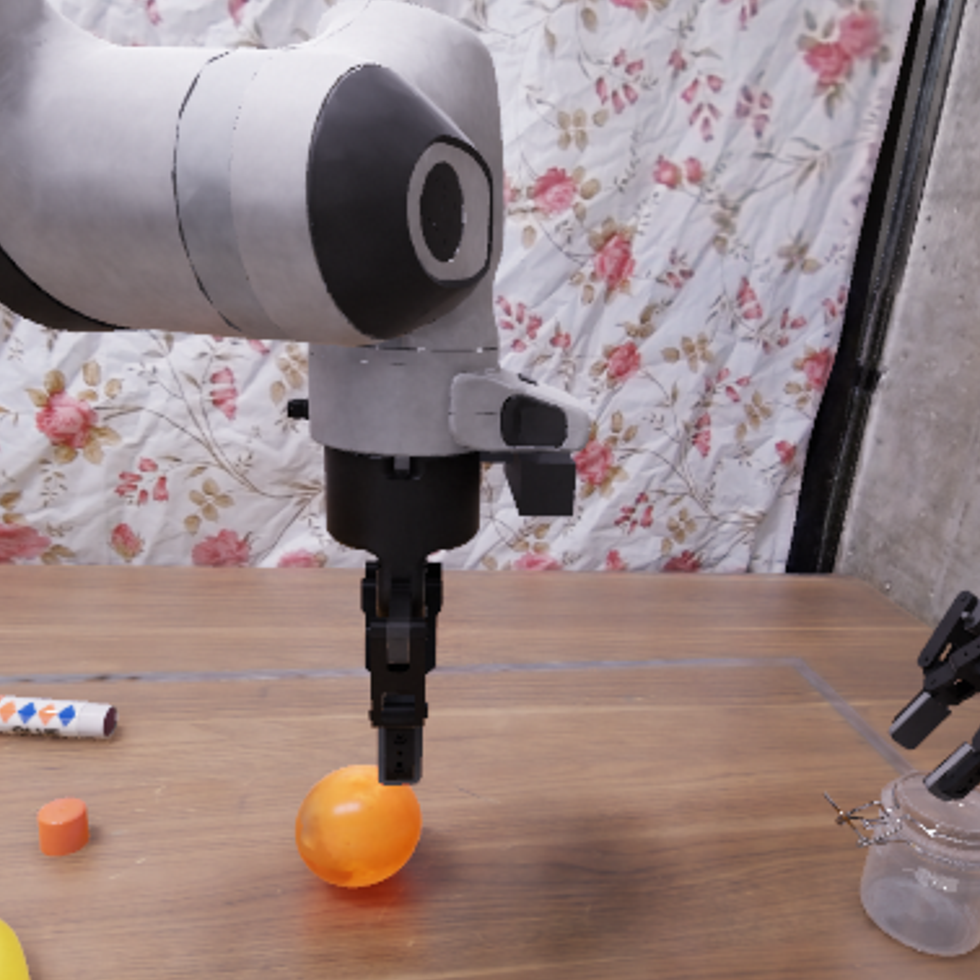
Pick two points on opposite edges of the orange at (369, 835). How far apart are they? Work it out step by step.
Physical size ≈ 7.3 cm
Opposite edges: (306, 796), (406, 858)
Size in pixels = √((406 − 306)² + (858 − 796)²) = 118 px
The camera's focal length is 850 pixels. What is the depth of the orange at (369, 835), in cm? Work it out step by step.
Depth = focal length × physical size ÷ size in pixels = 850 × 7.3 ÷ 118 = 52.6 cm
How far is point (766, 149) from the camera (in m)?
1.023
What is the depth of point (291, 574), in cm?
100.4
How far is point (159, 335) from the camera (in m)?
0.892
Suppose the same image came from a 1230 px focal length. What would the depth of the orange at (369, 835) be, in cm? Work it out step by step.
Depth = focal length × physical size ÷ size in pixels = 1230 × 7.3 ÷ 118 = 76.1 cm
